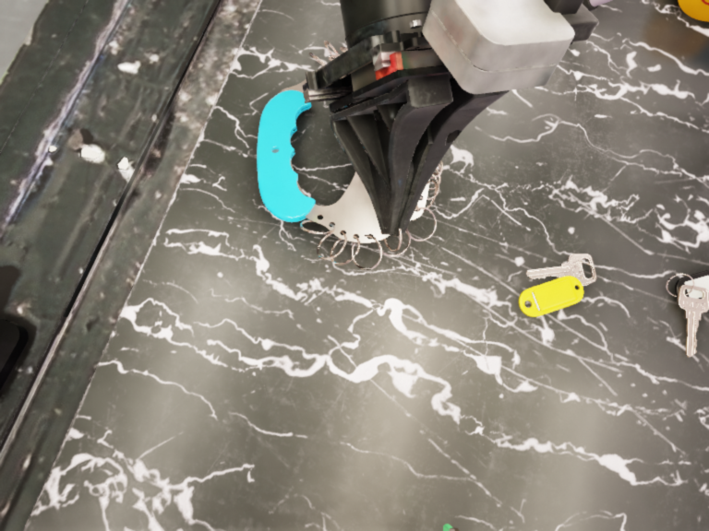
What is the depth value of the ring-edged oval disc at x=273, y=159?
38.1 cm
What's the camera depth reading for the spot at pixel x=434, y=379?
38.2 cm
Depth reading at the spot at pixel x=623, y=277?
41.0 cm
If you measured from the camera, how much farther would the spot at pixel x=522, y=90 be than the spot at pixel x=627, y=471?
6.7 cm
